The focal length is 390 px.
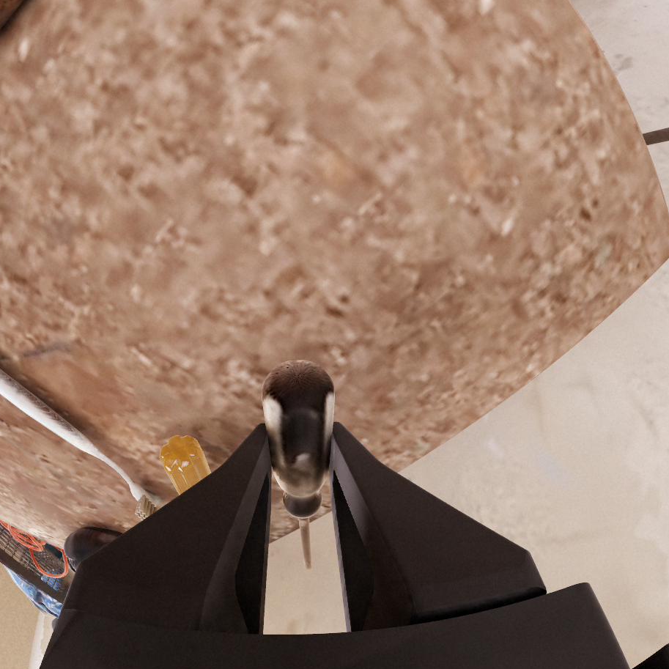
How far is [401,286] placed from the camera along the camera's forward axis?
0.114 m

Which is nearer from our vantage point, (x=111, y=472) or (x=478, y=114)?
(x=478, y=114)

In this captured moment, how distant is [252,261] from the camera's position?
10.5 centimetres

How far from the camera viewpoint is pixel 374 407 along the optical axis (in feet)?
0.478

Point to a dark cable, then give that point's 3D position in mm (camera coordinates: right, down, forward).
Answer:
[660, 137], at (186, -112, 147)

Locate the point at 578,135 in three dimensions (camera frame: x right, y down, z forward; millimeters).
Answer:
(71, -57, 88)

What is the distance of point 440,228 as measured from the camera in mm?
104

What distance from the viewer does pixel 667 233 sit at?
10.8cm

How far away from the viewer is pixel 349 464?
78 mm

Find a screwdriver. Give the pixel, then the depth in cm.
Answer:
[303, 440], 9.4 cm

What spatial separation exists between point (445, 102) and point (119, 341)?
0.120 m

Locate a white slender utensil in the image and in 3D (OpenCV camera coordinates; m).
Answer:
(16, 398), at (-0.125, 0.024, 0.117)

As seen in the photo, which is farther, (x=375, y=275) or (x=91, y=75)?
(x=375, y=275)

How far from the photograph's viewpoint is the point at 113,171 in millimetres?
84

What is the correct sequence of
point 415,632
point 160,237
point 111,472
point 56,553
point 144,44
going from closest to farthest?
point 415,632 < point 144,44 < point 160,237 < point 111,472 < point 56,553

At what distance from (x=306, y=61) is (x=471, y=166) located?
0.163 ft

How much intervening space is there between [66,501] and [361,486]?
0.698 ft

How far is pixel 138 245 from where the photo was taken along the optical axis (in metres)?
0.098

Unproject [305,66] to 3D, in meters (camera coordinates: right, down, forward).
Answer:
(-0.006, -0.062, 0.075)
